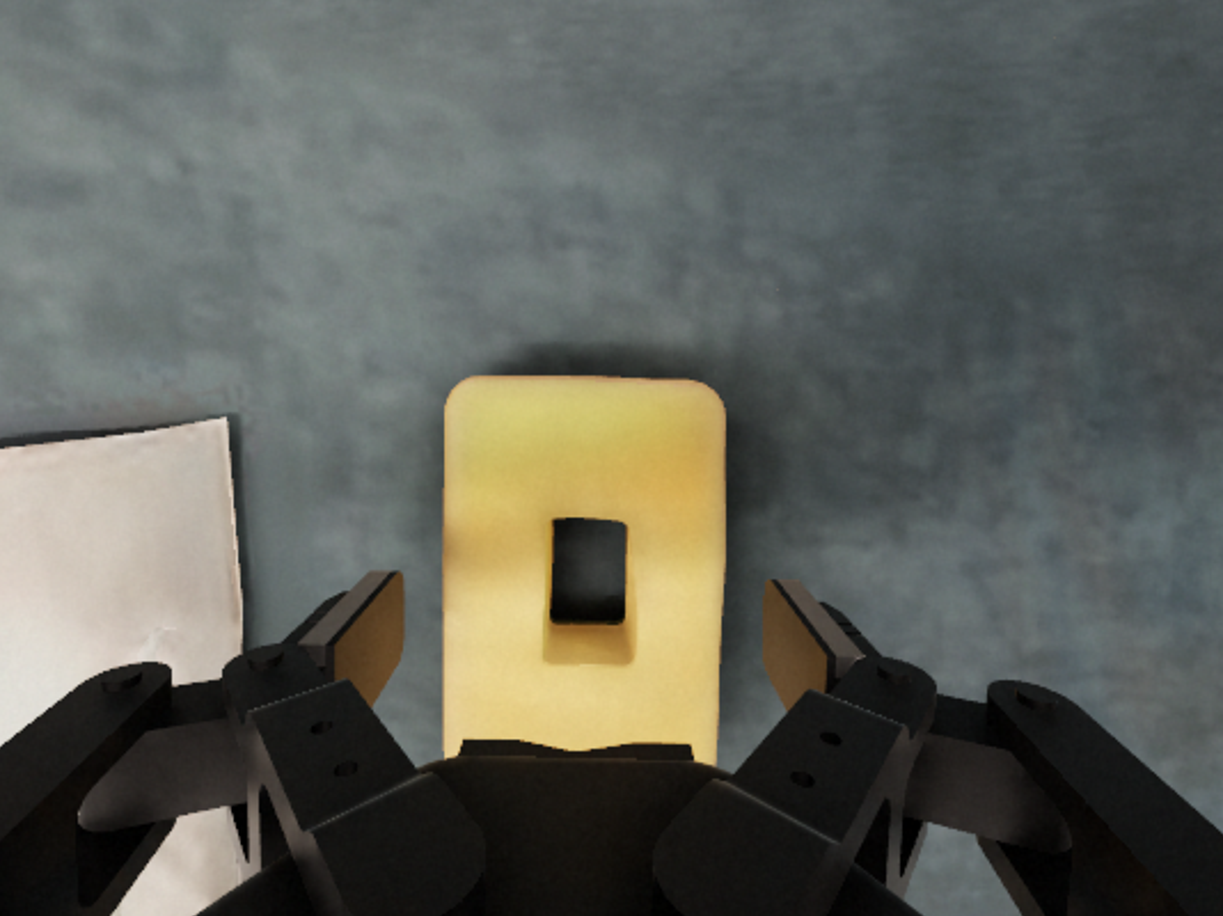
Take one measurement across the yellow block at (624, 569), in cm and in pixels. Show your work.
Physical size ≈ 7.1 cm
Edge pixels: (442, 566), (723, 571)
Size in the image = sqrt((723 - 442)^2 + (571 - 566)^2) = 281 px
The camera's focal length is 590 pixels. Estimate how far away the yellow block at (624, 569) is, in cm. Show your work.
Depth = focal length * physical size / size in the image = 590 * 7.1 / 281 = 14.9 cm
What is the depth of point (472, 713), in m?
0.153
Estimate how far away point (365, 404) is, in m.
0.172
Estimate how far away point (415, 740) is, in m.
0.180
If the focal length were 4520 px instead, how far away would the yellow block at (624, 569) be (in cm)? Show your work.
Depth = focal length * physical size / size in the image = 4520 * 7.1 / 281 = 114.2 cm
